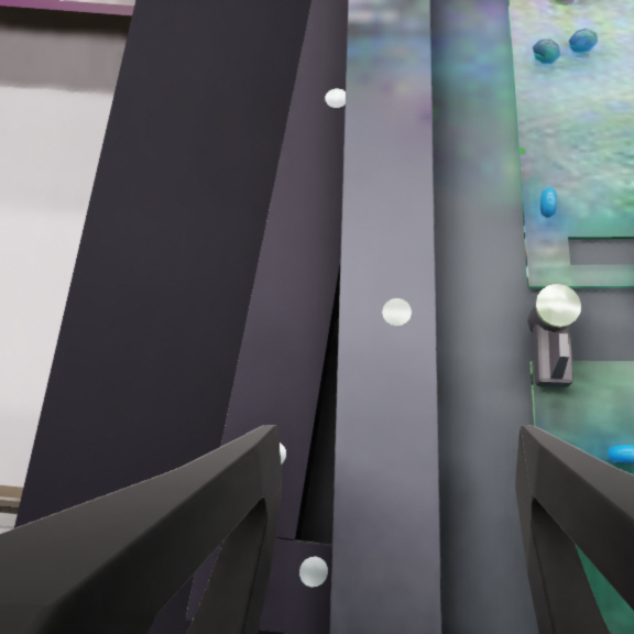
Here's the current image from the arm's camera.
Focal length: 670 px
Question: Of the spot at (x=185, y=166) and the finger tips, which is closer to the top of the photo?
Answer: The spot at (x=185, y=166).

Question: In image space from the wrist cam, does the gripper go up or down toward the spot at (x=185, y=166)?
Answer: Up.

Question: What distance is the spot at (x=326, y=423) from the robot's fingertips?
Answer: 38mm.

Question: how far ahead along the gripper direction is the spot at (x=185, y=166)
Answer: 154mm.

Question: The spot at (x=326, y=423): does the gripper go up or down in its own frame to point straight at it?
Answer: Down.

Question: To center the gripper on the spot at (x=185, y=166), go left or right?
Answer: Left.

